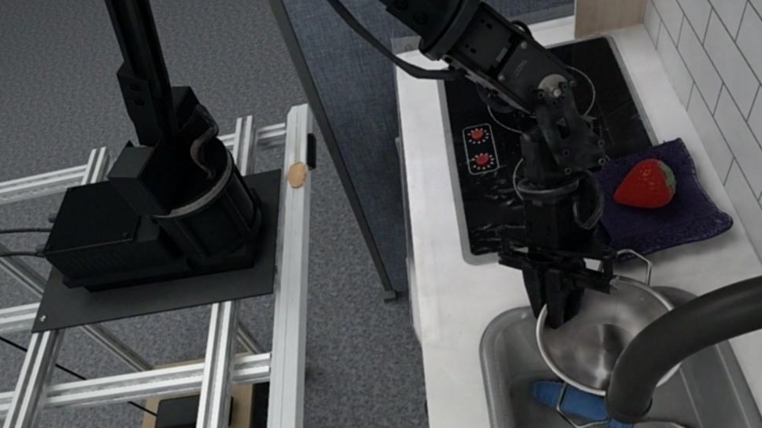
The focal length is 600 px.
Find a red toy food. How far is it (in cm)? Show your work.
Position in the image: (655, 189)
Endpoints: (635, 206), (664, 164)
Size in the image = √((664 - 635)² + (206 - 164)²) = 51 px
Actual size ≈ 4.0 cm
Distance from the camera = focal length · actual size / size in the image = 600 · 4.0 / 51 = 47.1 cm
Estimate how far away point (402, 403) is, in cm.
117.4
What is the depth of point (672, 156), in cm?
53.5
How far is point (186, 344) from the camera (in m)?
1.37
